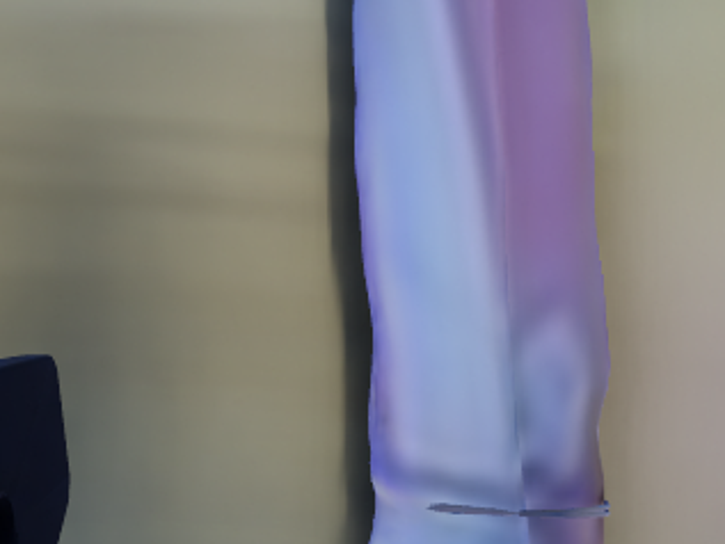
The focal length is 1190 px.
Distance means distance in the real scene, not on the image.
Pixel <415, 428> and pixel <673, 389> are 5.7 centimetres apart.
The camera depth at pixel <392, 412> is 18.2 centimetres.
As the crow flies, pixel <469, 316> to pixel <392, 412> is 2.0 centimetres.
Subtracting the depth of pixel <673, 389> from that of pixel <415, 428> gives -3.1 centimetres.
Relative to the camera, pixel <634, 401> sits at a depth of 20.9 centimetres.
